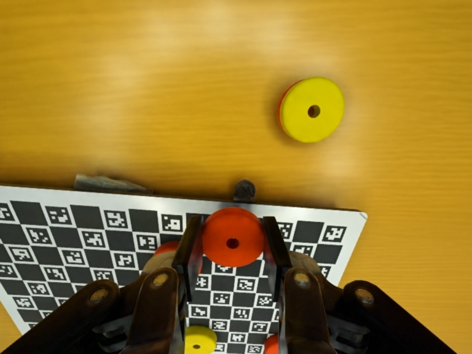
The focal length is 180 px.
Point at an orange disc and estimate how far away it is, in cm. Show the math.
Pixel: (247, 233)
Opposite edges: (202, 237), (263, 237)
Size in pixels = 263 - 202 = 61 px
True size ~ 3.4 cm
Distance from the camera = focal length * true size / size in pixels = 180 * 3.4 / 61 = 10.0 cm
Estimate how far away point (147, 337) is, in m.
0.048
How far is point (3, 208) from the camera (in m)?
0.128
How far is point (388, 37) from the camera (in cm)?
11.4
